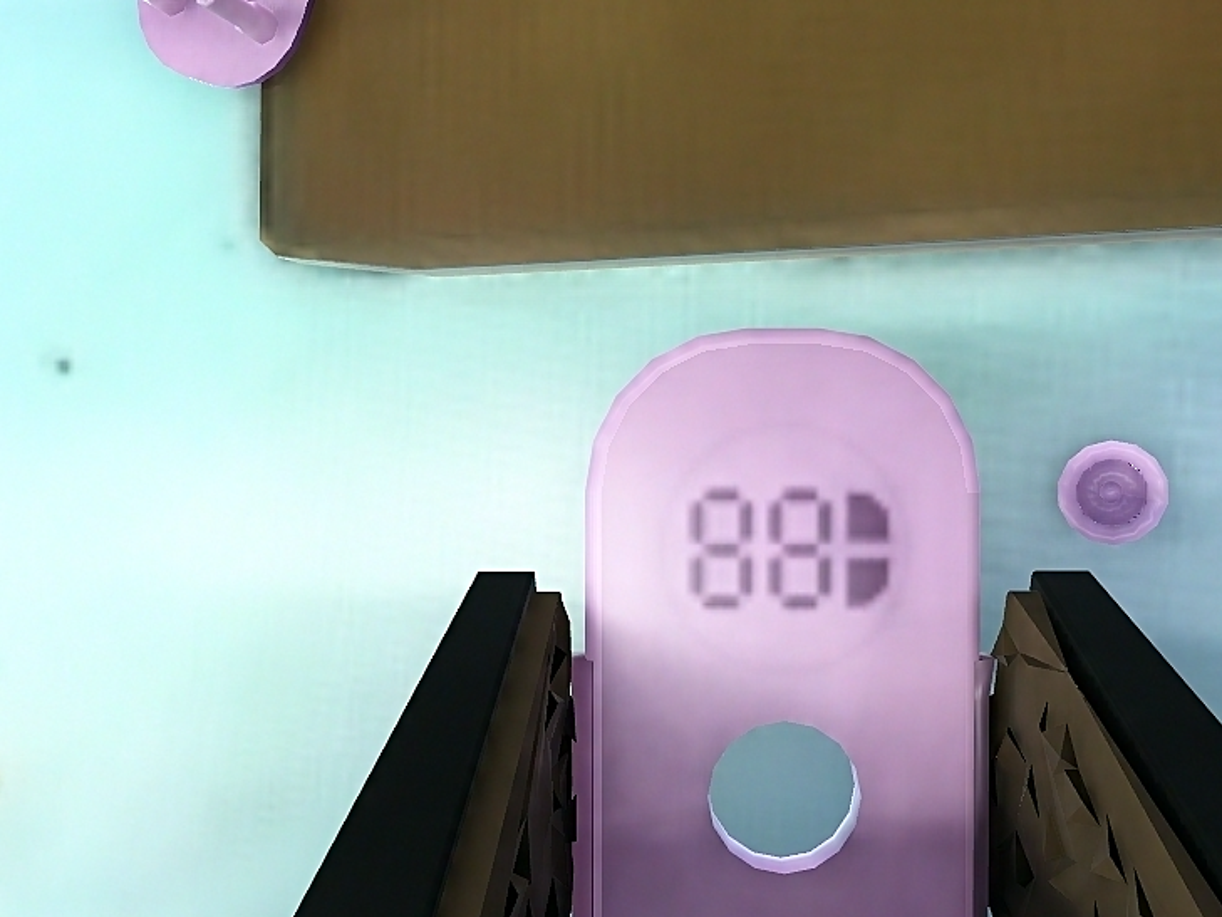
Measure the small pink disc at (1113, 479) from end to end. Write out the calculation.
Real span ≈ 1.1 cm
Endpoints: (1113, 441), (1113, 544)
Apparent span = 544 - 441 = 103 px
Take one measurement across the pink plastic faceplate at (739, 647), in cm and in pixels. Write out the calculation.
Real span ≈ 2.8 cm
Endpoints: (585, 647), (978, 647)
Apparent span = 978 - 585 = 393 px
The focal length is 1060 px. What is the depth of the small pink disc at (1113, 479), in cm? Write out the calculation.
Depth = focal length * real span / apparent span = 1060 * 1.1 / 103 = 11.3 cm
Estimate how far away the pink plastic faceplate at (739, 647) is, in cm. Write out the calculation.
Depth = focal length * real span / apparent span = 1060 * 2.8 / 393 = 7.6 cm
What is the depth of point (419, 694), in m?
0.061
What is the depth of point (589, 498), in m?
0.074
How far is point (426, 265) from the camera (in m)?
0.137
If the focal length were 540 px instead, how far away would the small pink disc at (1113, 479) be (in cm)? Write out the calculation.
Depth = focal length * real span / apparent span = 540 * 1.1 / 103 = 5.8 cm
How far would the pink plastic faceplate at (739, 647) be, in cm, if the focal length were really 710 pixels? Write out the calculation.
Depth = focal length * real span / apparent span = 710 * 2.8 / 393 = 5.1 cm
